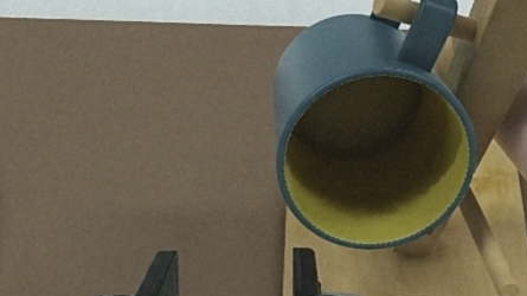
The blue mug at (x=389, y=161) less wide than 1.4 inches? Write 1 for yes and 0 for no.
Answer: 0
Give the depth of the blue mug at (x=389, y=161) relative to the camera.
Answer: The blue mug at (x=389, y=161) lies at roughly 14.2 inches from the camera.
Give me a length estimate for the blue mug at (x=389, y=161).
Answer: In the real world, the longest dimension of the blue mug at (x=389, y=161) is about 4.3 inches.
